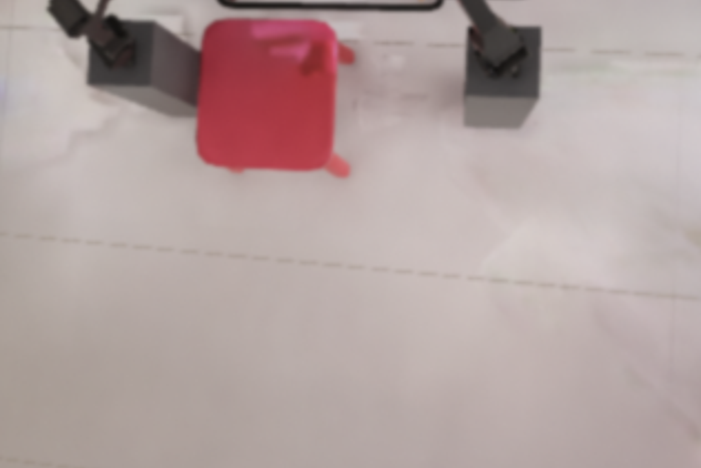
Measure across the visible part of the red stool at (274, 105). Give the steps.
True size ≈ 34.7 cm
Opposite edges: (272, 170), (278, 20)
Apparent size = √((278 - 272)² + (170 - 20)²) = 150 px
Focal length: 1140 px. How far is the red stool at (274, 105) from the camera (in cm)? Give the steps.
Depth = focal length × true size / apparent size = 1140 × 34.7 / 150 = 263.7 cm
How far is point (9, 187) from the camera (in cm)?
319.9
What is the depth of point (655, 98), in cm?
284.3
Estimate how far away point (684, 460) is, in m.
2.738
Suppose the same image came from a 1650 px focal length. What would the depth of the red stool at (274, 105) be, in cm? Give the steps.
Depth = focal length × true size / apparent size = 1650 × 34.7 / 150 = 381.7 cm
